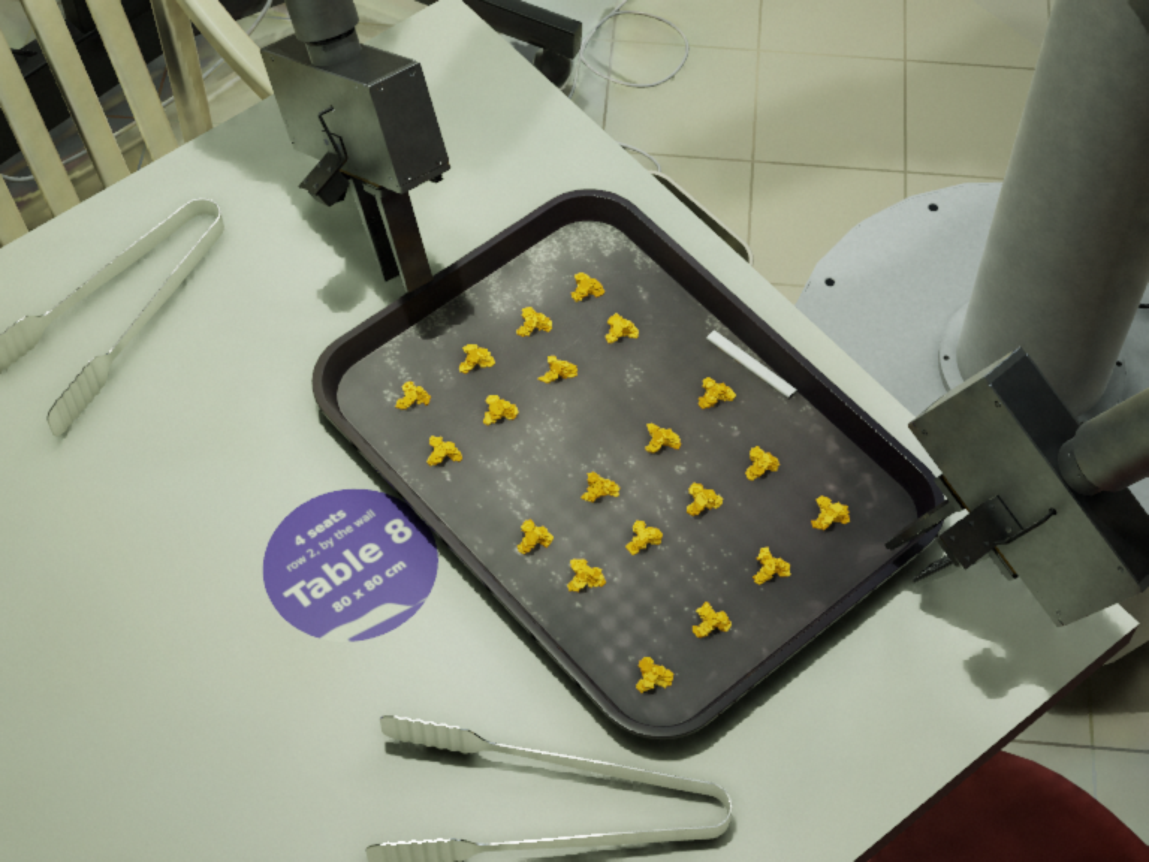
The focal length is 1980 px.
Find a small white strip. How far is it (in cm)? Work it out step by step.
Position in the image: (786, 391)
Edges: (709, 334), (793, 394)
Span in the image = sqrt((793 - 709)**2 + (394 - 334)**2) = 103 px
Actual span ~ 8.2 cm
Depth = focal length * actual span / span in the image = 1980 * 8.2 / 103 = 157.6 cm
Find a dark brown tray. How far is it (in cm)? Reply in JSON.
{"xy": [878, 488], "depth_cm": 144.4}
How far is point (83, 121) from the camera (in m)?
1.972
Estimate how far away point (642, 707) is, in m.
1.348
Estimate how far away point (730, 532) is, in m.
1.424
